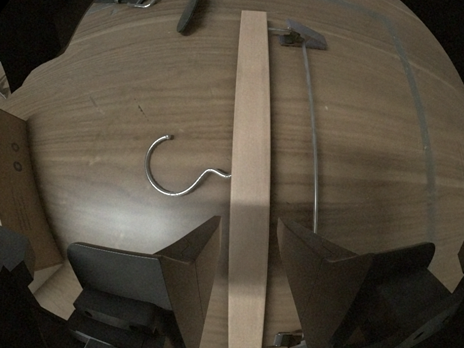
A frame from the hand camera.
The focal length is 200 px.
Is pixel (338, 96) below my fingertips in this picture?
no
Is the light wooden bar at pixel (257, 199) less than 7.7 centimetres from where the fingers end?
yes
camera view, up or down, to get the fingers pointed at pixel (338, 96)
up
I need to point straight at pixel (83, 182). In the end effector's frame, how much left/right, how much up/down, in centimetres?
left by 15.3 and up by 1.0
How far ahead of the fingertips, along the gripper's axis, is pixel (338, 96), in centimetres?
8.5
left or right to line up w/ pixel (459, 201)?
right
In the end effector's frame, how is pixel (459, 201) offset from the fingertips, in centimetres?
right by 29.0, down by 1.9 and forward by 4.1
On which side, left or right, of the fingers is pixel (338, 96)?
right
